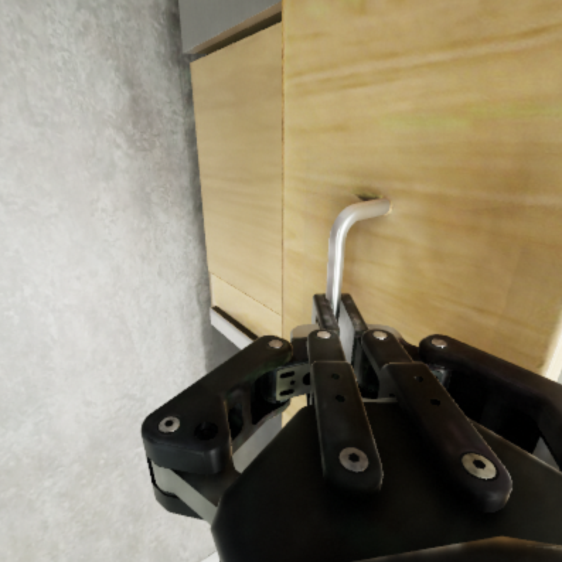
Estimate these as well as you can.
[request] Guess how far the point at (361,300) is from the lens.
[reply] About 187 millimetres from the camera.
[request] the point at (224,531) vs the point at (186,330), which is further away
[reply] That's the point at (186,330).
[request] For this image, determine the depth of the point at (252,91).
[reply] It's roughly 564 millimetres from the lens.
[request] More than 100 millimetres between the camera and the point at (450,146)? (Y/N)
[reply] Y
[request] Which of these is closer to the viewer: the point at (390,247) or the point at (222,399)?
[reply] The closer one is the point at (222,399).
